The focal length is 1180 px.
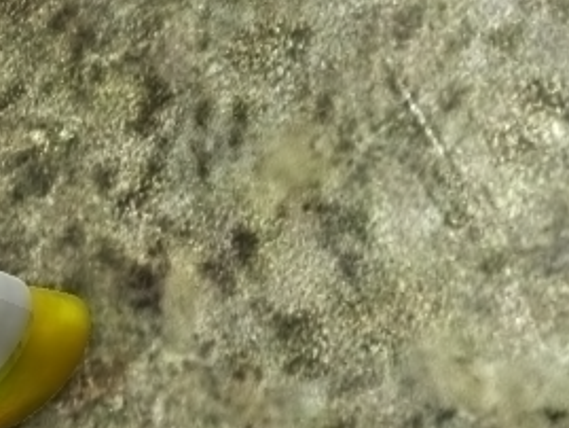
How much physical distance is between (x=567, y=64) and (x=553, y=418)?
83mm

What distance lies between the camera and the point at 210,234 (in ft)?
0.996

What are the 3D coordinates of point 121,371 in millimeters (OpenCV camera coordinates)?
(-42, 40, 306)

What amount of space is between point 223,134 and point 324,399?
73 mm

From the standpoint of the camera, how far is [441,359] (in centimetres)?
27.7

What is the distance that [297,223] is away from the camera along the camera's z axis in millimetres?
296

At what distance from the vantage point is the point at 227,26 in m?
0.312

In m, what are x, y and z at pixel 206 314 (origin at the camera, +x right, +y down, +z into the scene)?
(-0.020, 0.025, 0.300)

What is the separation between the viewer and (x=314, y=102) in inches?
11.79

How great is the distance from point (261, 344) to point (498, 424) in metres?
0.062

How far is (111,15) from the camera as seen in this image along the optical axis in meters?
0.325

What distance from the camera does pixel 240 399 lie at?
29.3 centimetres

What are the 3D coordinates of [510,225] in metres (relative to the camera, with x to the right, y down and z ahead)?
(0.054, 0.003, 0.276)

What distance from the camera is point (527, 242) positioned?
0.274 meters

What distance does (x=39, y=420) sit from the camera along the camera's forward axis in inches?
12.27
